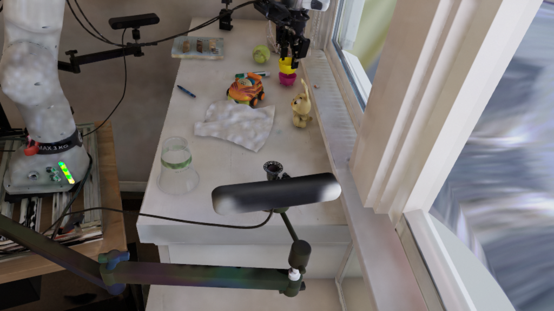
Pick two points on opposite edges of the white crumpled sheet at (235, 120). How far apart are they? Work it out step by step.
Real span ≈ 19.1 cm
Opposite edges: (206, 112), (270, 130)
Span in pixels = √((270 − 206)² + (130 − 112)²) = 66 px
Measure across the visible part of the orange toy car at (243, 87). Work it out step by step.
Real span ≈ 10.5 cm
Opposite edges: (231, 83), (264, 94)
Span in pixels = √((264 − 231)² + (94 − 83)²) = 35 px
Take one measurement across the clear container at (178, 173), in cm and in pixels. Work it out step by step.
Real span ≈ 12.9 cm
Opposite edges: (175, 195), (184, 138)
Span in pixels = √((184 − 175)² + (195 − 138)²) = 58 px
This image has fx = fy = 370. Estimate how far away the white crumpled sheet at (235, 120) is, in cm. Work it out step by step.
Depth = focal length × real span / span in pixels = 370 × 19.1 / 66 = 107.1 cm
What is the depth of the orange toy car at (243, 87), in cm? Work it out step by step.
Depth = focal length × real span / span in pixels = 370 × 10.5 / 35 = 111.0 cm
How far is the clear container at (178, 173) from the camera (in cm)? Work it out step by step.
Depth = focal length × real span / span in pixels = 370 × 12.9 / 58 = 82.3 cm
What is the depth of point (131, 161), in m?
2.088
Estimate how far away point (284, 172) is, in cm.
87.4
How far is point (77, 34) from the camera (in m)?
1.618
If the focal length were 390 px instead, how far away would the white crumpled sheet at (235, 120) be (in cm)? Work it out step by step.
Depth = focal length × real span / span in pixels = 390 × 19.1 / 66 = 112.9 cm
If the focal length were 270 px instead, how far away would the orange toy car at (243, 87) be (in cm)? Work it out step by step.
Depth = focal length × real span / span in pixels = 270 × 10.5 / 35 = 81.0 cm
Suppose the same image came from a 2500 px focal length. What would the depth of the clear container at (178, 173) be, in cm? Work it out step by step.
Depth = focal length × real span / span in pixels = 2500 × 12.9 / 58 = 556.0 cm
